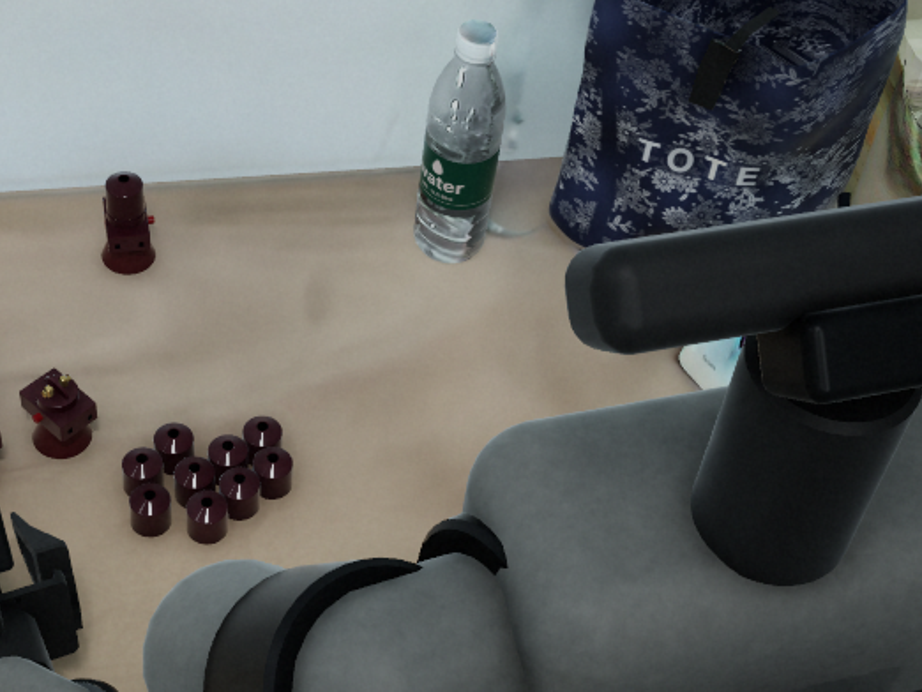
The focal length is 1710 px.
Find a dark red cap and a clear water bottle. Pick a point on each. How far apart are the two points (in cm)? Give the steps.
Dark red cap: pixel (234, 481), depth ≈ 122.7 cm
Clear water bottle: pixel (458, 135), depth ≈ 131.4 cm
Gap in the image plane ≈ 30.6 cm
Depth gap = 131.4 - 122.7 = 8.7 cm
Total distance = sqrt(gap in the image plane^2 + depth gap^2) = sqrt(30.6^2 + 8.7^2) = 31.8 cm
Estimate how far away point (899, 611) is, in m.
0.63
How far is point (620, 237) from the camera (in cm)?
142.9
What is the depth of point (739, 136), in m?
1.31
